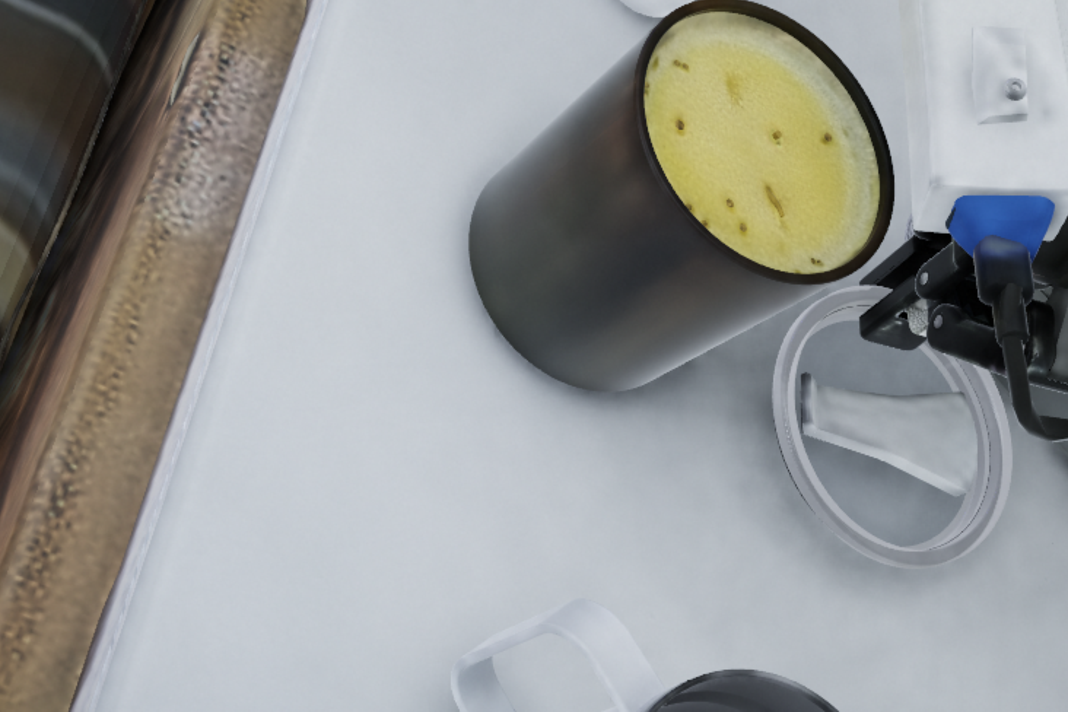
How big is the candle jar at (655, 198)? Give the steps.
Physical size ≈ 12.9 cm
Edges: (478, 293), (862, 89)
Size in pixels = sqrt((862 - 478)^2 + (293 - 89)^2) = 435 px
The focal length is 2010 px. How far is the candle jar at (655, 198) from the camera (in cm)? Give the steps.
Depth = focal length * physical size / size in pixels = 2010 * 12.9 / 435 = 59.6 cm
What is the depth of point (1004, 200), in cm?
45.9
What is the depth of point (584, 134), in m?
0.559
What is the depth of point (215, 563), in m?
0.530
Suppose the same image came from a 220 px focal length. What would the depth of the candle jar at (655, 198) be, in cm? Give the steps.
Depth = focal length * physical size / size in pixels = 220 * 12.9 / 435 = 6.5 cm
